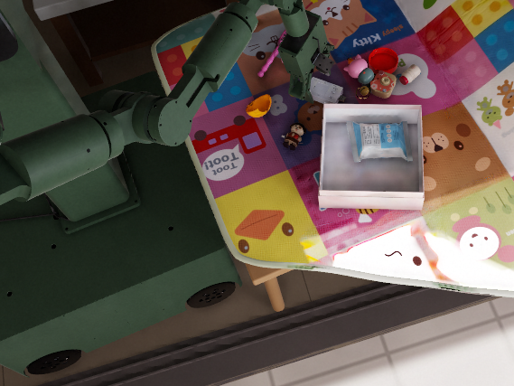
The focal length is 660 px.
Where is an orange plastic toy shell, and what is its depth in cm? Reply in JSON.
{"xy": [259, 105], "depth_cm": 141.9}
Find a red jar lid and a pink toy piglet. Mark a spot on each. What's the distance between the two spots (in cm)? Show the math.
Red jar lid: at (376, 59), depth ≈ 146.3 cm
Pink toy piglet: at (360, 69), depth ≈ 141.5 cm
Offset across the image ≈ 4.8 cm
Depth offset = 146.3 - 141.5 = 4.8 cm
Straight-line distance = √(offset across the image² + depth offset²) = √(4.8² + 4.8²) = 6.8 cm
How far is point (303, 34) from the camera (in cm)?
117.9
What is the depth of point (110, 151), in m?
0.910
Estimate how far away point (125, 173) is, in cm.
156.0
